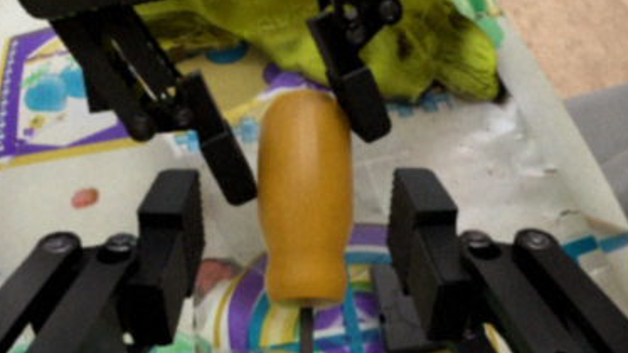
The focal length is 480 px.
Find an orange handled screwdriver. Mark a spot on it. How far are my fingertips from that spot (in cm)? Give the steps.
Where the fingertips would meet: pixel (297, 217), depth: about 9.2 cm
Orange handled screwdriver: pixel (292, 150), depth: about 11.1 cm
Ahead = object depth - fingertip depth = 11.1 - 9.2 = 1.9 cm
Right of the fingertips: about -0.1 cm
Down from the fingertips: about -1.3 cm
Distance = sqrt(ahead^2 + right^2 + down^2) = sqrt(1.9^2 + (-0.1)^2 + (-1.3)^2) = 2.3 cm
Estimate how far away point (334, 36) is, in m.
0.113
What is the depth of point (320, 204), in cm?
10.5
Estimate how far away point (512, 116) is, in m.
0.286
